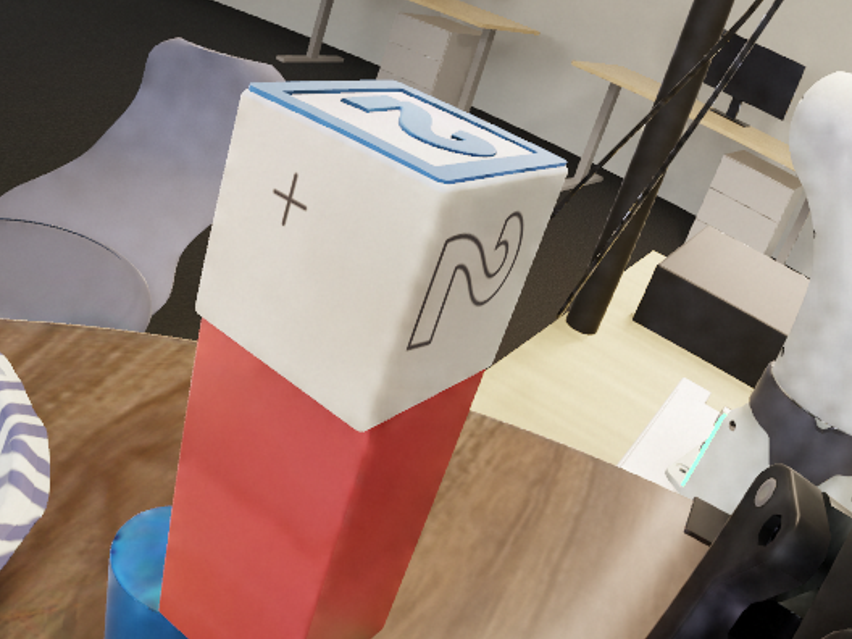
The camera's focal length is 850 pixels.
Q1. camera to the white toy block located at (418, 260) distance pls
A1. 0.084 m

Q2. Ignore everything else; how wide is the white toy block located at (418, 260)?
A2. 0.040 m

